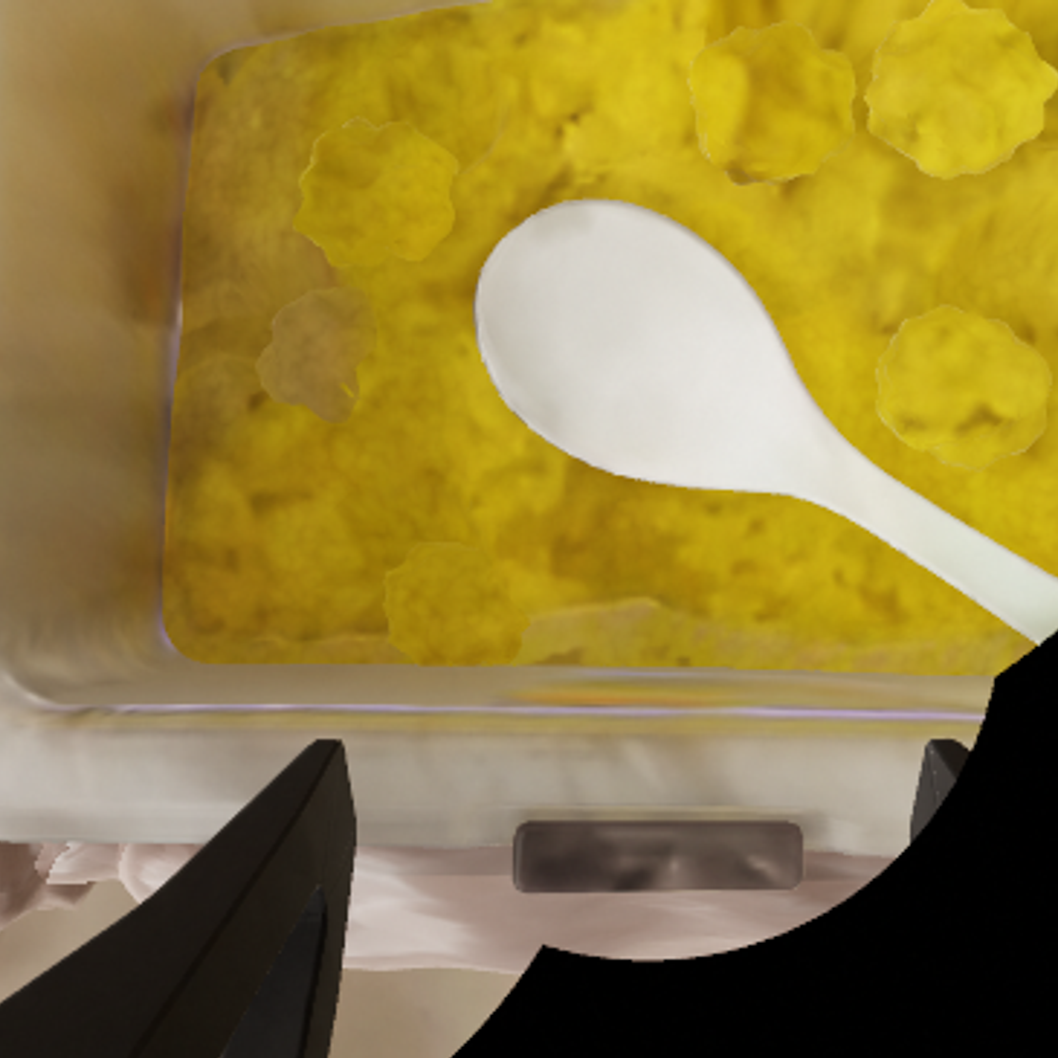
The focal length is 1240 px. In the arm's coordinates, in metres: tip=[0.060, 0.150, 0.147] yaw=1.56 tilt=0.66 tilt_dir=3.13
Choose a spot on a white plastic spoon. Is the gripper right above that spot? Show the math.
White plastic spoon: pixel (711, 372)
Spot straight below the gripper: (619, 702)
Offset right in the picture ≈ 0.025 m
Offset up in the picture ≈ 0.084 m
Picture right, in the arm's axes = (cos(yaw), sin(yaw)) = (cos(1.56), sin(1.56)) = (0.011, 1.000)
Picture up, in the arm's axes = (-sin(yaw), cos(yaw)) = (-1.000, 0.011)
Move = offset right · picture right + offset up · picture up = 0.025 · (0.011, 1.000) + 0.084 · (-1.000, 0.011) = (-0.084, 0.026) m
New position = tip + move = (0.060, 0.150) + (-0.084, 0.026) = (-0.024, 0.176) m
Distance to move = √((-0.084)² + 0.026²) = 0.088 m
Lined up (within 0.02 m)? 0.088 ≥ 0.02, so no
